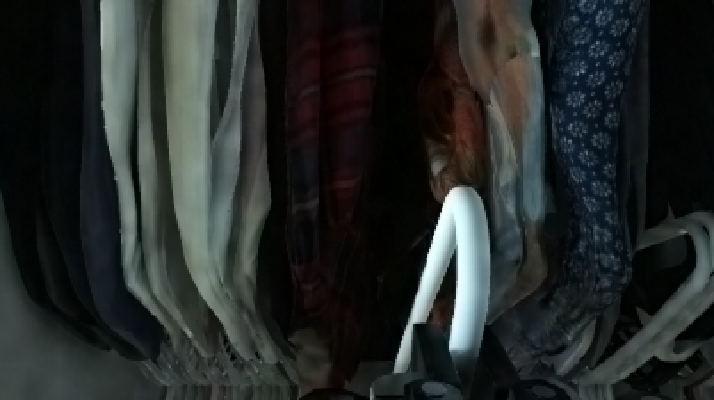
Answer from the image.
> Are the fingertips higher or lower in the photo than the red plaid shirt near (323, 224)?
Lower
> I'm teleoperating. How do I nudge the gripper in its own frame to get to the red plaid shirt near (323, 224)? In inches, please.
1.9 inches left, 0.7 inches down and 10.2 inches forward
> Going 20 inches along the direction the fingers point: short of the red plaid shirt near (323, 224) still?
No
